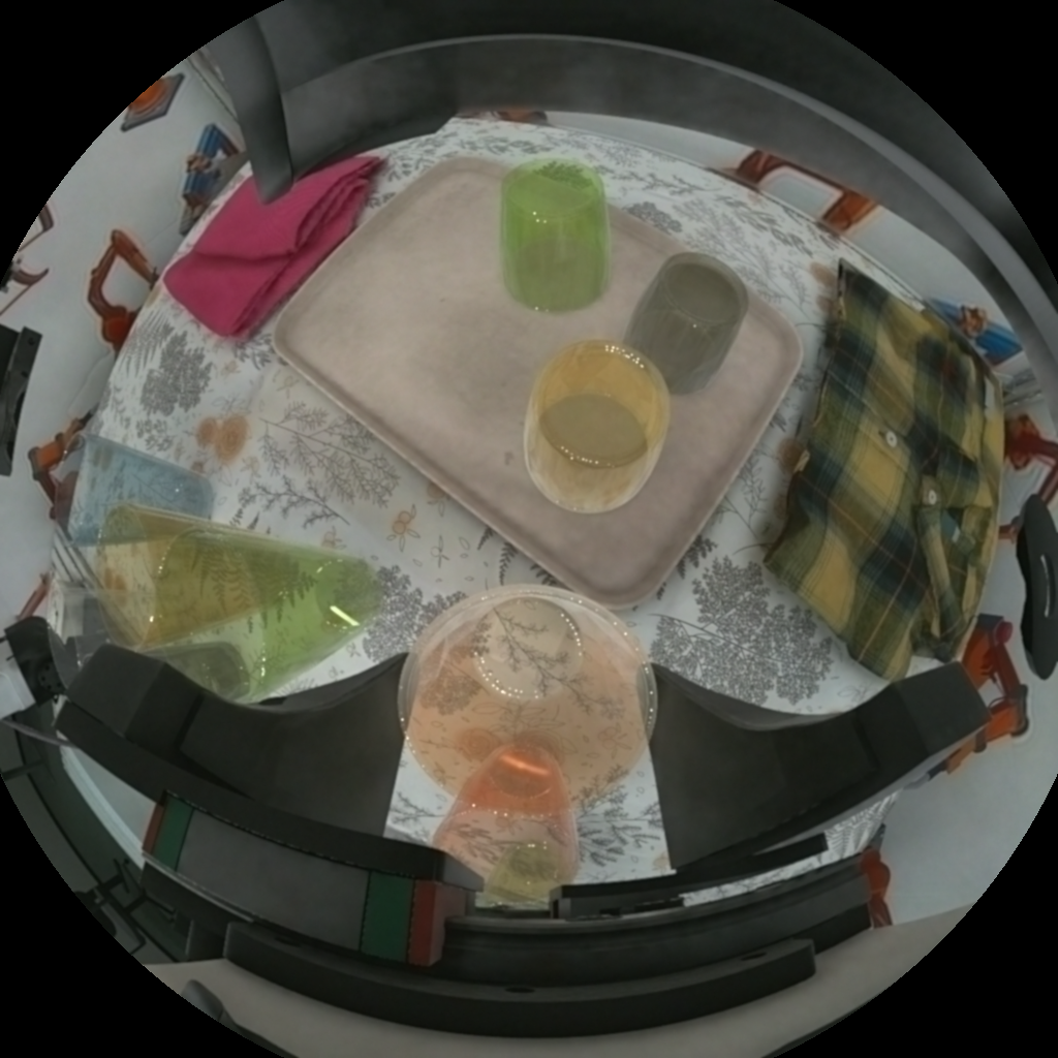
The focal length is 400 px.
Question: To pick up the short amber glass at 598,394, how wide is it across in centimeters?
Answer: 6.2 cm

